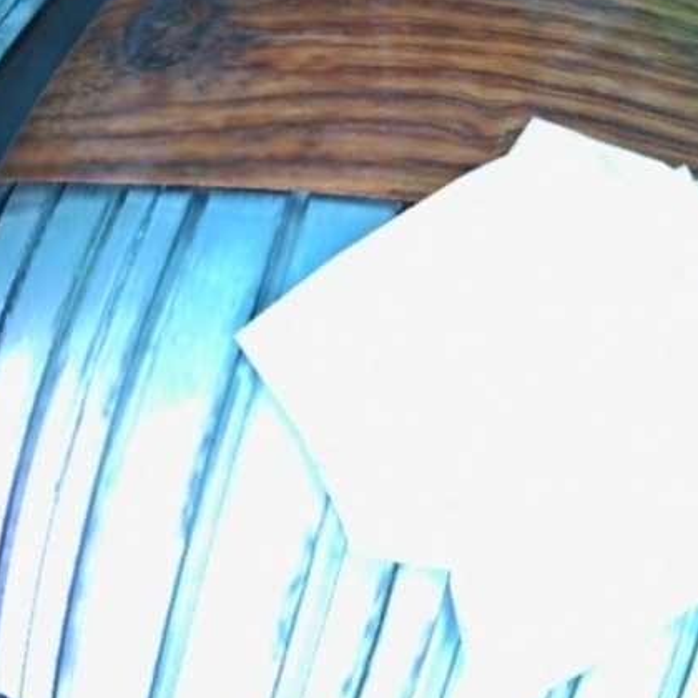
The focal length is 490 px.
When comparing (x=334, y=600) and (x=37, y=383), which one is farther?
(x=37, y=383)

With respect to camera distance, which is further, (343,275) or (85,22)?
(85,22)

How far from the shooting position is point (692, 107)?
0.16m

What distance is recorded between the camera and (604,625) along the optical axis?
11.2cm

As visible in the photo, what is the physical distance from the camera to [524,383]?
12.0 centimetres

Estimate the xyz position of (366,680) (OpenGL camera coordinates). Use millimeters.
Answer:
(6, -98, -123)

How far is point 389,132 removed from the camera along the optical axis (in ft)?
0.56

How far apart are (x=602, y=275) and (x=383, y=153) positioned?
3.52 inches

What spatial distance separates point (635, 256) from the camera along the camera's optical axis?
0.415ft

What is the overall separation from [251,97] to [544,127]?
120 millimetres

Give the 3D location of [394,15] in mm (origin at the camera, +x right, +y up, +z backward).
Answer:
(23, 154, -192)

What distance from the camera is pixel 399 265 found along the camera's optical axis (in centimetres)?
14.0

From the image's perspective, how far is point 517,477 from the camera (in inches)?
4.69

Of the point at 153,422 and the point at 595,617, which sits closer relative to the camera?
the point at 595,617

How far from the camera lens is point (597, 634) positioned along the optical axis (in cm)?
11.2

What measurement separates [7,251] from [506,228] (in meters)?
0.21

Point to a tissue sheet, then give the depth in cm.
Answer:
(549, 441), 11.9 cm
